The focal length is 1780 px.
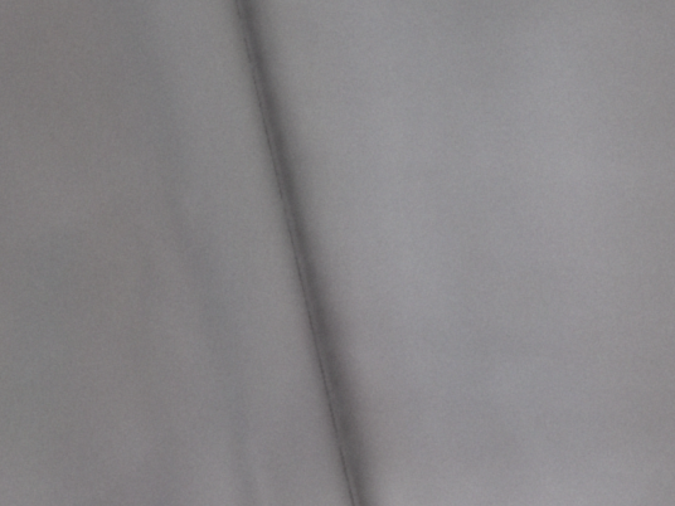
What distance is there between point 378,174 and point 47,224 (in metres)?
0.072

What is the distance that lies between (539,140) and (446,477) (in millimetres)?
77

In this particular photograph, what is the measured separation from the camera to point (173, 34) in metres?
0.294

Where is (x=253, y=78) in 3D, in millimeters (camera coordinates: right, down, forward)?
(-15, -31, 316)

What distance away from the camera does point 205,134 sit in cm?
30.3

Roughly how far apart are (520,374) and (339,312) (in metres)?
0.037

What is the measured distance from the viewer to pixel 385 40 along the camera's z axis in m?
0.303

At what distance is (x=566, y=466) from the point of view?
1.073 feet

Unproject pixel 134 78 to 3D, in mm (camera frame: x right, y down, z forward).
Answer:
(-32, -27, 284)

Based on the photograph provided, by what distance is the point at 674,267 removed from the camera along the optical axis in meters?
0.298

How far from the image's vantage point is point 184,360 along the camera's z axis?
0.298 m

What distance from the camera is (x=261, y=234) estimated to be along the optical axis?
0.320 metres

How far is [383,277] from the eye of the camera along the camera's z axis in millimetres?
326

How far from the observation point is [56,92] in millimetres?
267

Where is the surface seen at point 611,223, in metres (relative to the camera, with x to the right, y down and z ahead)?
(0.046, -0.005, 0.299)
